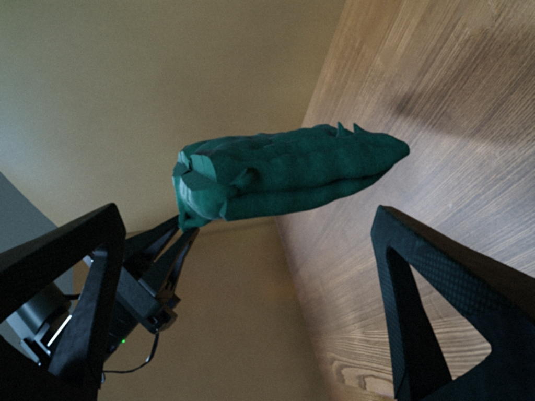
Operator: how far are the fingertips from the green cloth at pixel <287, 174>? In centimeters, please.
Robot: 10.2
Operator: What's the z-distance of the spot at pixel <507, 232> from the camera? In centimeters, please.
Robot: 20.2
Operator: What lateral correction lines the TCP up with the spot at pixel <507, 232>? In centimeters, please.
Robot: right: 25.1
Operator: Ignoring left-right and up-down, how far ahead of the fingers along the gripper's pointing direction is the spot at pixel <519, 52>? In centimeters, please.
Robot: 13.2
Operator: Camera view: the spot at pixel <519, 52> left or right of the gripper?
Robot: right
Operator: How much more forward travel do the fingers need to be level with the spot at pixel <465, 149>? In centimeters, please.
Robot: 16.1
